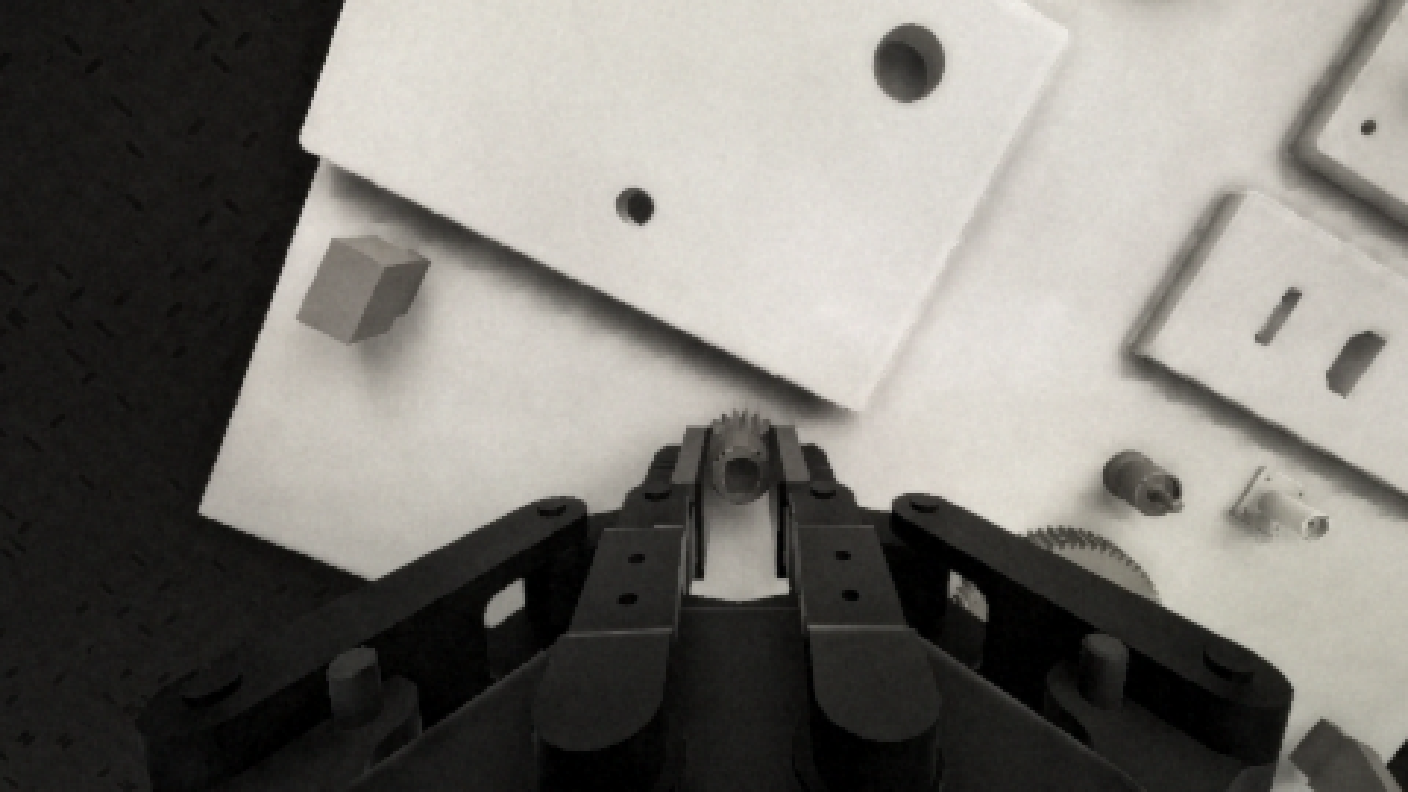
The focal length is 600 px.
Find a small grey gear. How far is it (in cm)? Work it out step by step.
Position in the image: (728, 476)
Endpoints: (740, 416), (740, 503)
Apparent size = 503 - 416 = 87 px
True size ~ 2.4 cm
Depth = focal length * true size / apparent size = 600 * 2.4 / 87 = 16.6 cm
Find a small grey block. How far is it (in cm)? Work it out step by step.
Position in the image: (347, 294)
Endpoints: (337, 339), (387, 240)
Apparent size = sqrt((387 - 337)**2 + (339 - 240)**2) = 111 px
True size ~ 2.6 cm
Depth = focal length * true size / apparent size = 600 * 2.6 / 111 = 14.1 cm
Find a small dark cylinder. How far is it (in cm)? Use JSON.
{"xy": [1127, 479], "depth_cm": 16.8}
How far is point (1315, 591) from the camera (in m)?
0.19
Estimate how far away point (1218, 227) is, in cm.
15.9
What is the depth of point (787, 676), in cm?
7.0
